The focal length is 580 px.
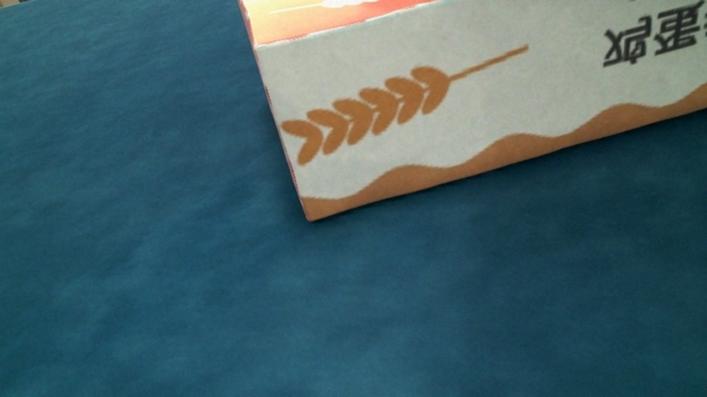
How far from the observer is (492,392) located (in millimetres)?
109

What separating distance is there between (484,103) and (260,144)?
3.30 inches

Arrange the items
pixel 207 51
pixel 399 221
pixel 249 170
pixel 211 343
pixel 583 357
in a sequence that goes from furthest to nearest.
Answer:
pixel 207 51, pixel 249 170, pixel 399 221, pixel 211 343, pixel 583 357

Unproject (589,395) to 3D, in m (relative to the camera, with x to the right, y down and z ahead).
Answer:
(0.043, 0.036, 0.105)

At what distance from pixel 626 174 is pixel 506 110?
0.036 metres

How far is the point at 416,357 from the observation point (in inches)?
4.67

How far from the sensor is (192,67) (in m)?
0.271

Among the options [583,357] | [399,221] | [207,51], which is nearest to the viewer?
[583,357]

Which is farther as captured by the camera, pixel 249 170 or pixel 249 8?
pixel 249 170

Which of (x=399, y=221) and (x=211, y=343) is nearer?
(x=211, y=343)

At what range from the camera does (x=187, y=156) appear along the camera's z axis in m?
0.204

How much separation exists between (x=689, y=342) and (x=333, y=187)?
3.44 inches

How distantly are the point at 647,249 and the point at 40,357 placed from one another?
0.144m

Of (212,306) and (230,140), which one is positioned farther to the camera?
(230,140)

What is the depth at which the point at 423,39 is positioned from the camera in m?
0.136

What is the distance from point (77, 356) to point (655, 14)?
0.541ft

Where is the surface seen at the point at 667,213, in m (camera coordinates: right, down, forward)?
(0.075, 0.004, 0.138)

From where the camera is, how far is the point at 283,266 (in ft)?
0.487

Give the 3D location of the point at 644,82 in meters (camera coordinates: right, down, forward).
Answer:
(0.079, -0.032, 0.157)

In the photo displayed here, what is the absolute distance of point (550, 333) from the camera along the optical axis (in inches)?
4.62

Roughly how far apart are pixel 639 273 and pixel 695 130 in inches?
2.41

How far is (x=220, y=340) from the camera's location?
0.132 metres

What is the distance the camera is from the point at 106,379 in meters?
0.129
